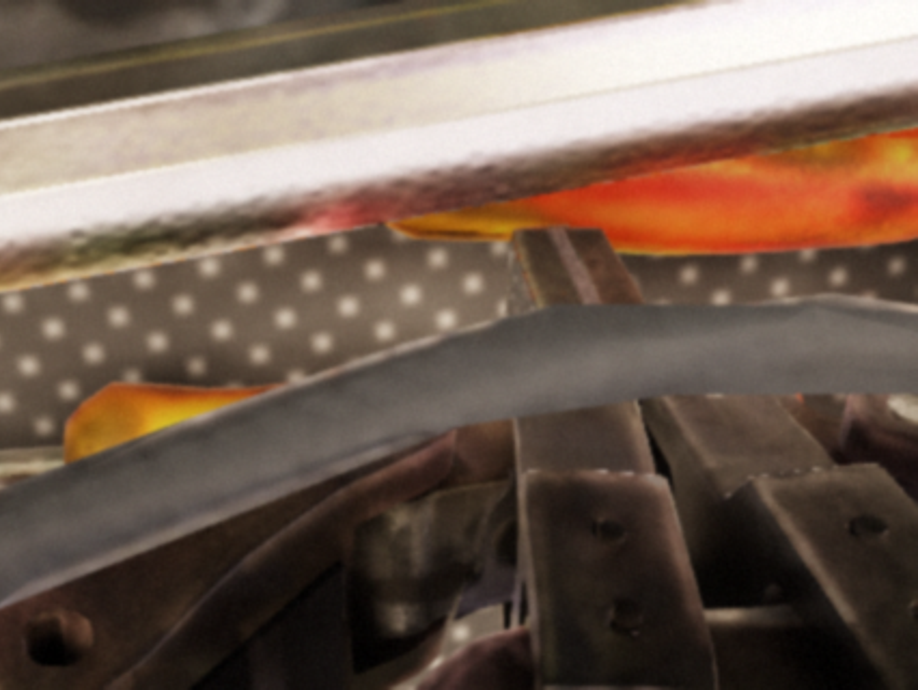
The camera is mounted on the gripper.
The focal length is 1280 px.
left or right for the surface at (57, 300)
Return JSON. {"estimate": "left"}
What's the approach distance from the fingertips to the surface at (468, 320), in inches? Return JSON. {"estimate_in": 1.1}
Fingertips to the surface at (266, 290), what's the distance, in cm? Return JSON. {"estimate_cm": 4.7}
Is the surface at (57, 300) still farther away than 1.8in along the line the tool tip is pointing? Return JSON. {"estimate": false}
